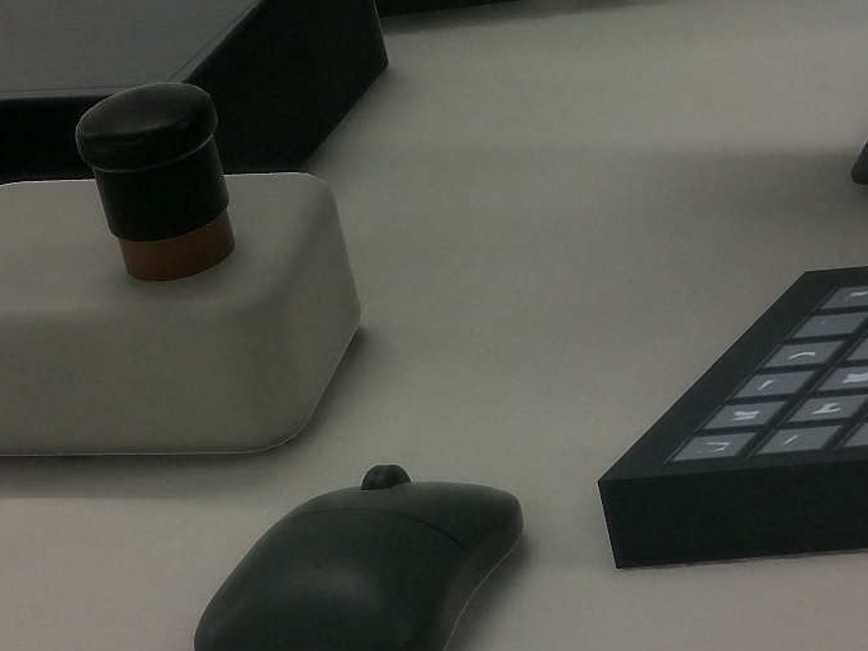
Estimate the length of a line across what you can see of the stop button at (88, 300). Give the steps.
Actual span ~ 8.3 cm
Endpoints: (79, 119), (96, 454)
Apparent span = sqrt((96 - 79)**2 + (454 - 119)**2) = 335 px
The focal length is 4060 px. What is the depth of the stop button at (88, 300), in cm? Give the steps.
Distance = focal length * actual span / apparent span = 4060 * 8.3 / 335 = 100.6 cm
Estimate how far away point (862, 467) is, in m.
0.870
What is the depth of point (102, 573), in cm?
94.5
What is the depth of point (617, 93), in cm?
114.2
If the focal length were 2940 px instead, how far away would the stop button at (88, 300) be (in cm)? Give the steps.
Distance = focal length * actual span / apparent span = 2940 * 8.3 / 335 = 72.8 cm
